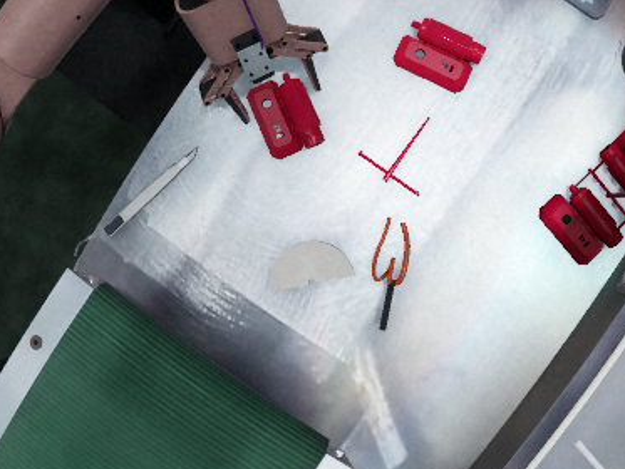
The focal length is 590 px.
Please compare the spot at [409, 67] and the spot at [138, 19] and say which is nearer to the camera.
The nearer one is the spot at [409, 67].
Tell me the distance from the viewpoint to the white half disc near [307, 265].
Roughly 690 mm from the viewpoint.
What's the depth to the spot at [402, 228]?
That's 681 mm.
